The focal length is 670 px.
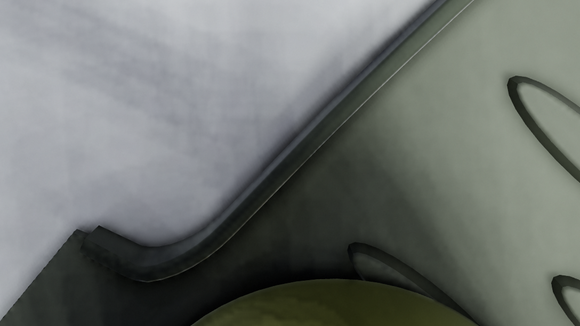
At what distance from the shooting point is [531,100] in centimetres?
8.8

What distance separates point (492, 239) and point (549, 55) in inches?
1.06

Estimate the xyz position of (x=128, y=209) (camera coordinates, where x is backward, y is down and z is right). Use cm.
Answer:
(-10.0, 0.7, -2.4)

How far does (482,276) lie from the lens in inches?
3.82

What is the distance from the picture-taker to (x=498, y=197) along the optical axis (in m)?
0.094

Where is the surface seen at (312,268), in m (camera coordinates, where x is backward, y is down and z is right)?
(-0.098, 0.016, 0.003)

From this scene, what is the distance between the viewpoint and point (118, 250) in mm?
97

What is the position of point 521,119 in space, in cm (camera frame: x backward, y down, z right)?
(-9.1, -0.6, 3.2)

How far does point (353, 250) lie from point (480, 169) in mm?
21

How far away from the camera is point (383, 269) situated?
9.4 centimetres

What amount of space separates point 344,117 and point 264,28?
0.018m

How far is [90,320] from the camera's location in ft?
0.337

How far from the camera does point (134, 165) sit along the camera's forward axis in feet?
0.323

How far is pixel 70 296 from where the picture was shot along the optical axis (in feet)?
0.334

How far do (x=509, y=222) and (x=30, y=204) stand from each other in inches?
2.77

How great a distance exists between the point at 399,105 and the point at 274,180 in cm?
2.0

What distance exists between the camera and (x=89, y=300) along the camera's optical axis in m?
0.102

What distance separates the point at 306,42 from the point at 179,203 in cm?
3.0
